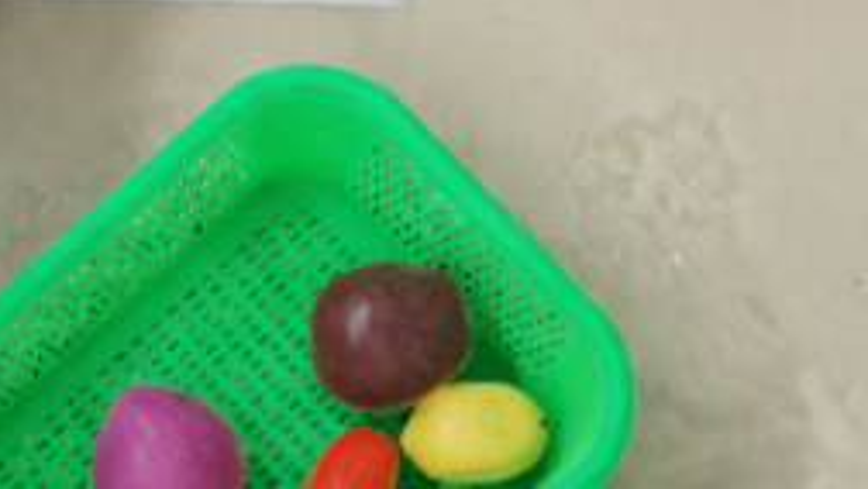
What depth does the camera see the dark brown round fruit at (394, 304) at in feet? ~13.7 feet
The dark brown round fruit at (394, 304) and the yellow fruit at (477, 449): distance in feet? ~0.3 feet
